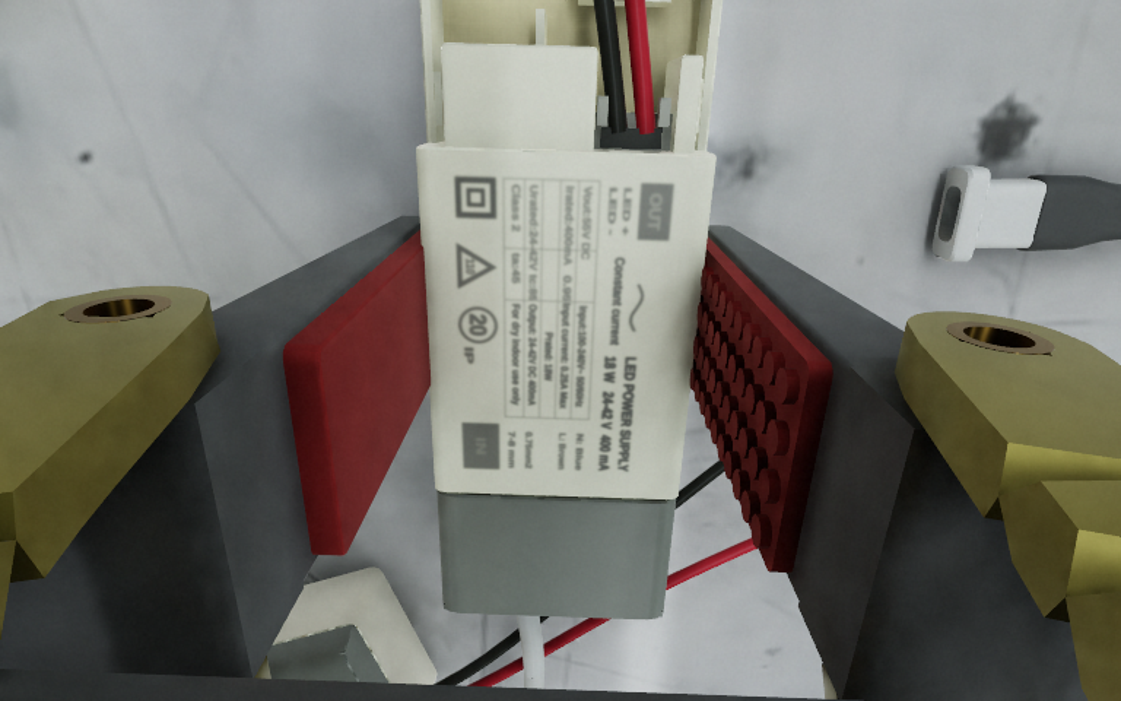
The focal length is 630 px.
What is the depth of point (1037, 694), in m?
0.04
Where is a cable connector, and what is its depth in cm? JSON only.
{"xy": [1031, 212], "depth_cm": 11.7}
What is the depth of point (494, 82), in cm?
8.0
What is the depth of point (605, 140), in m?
0.09
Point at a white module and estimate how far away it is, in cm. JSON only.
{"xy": [575, 403], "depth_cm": 9.5}
